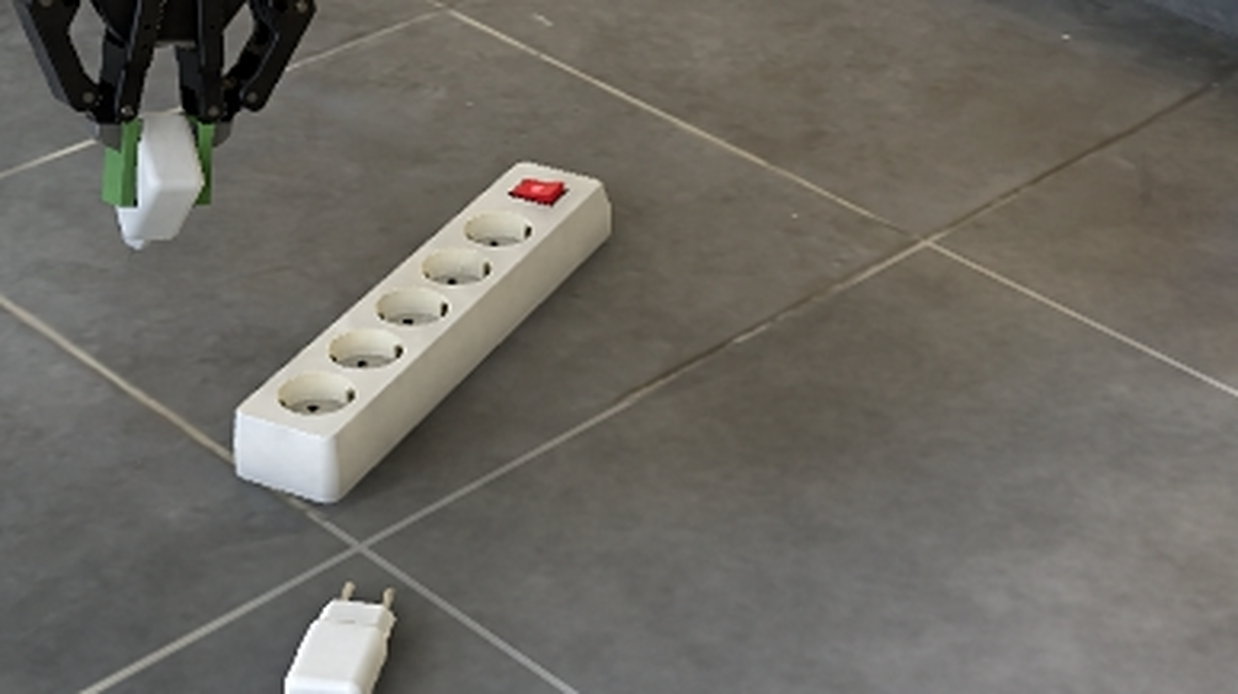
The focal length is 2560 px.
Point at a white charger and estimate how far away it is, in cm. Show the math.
Position in the image: (158, 161)
Opposite edges: (147, 242), (179, 115)
Apparent size = sqrt((179 - 147)**2 + (242 - 115)**2) = 131 px
Real size ~ 6.2 cm
Distance from the camera = focal length * real size / apparent size = 2560 * 6.2 / 131 = 121.2 cm
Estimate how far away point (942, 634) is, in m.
1.123
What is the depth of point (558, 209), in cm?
136.3
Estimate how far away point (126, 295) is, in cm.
133.2
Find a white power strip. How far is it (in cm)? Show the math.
Position in the image: (398, 375)
Opposite edges: (377, 286), (465, 377)
Apparent size = sqrt((465 - 377)**2 + (377 - 286)**2) = 127 px
Real size ~ 6.4 cm
Distance from the camera = focal length * real size / apparent size = 2560 * 6.4 / 127 = 129.0 cm
